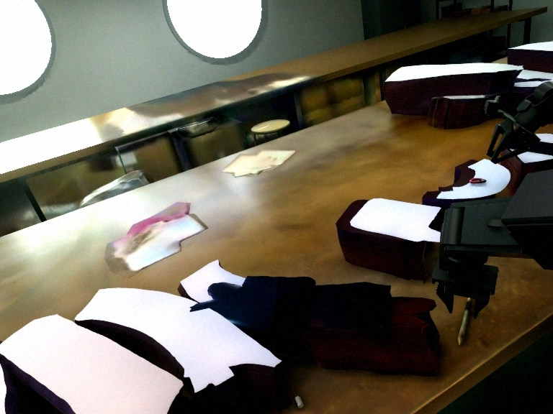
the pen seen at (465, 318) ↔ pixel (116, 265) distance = 3 feet
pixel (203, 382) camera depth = 2 feet
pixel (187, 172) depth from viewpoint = 6 feet
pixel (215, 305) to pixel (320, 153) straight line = 4 feet
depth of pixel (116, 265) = 4 feet
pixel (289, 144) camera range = 6 feet
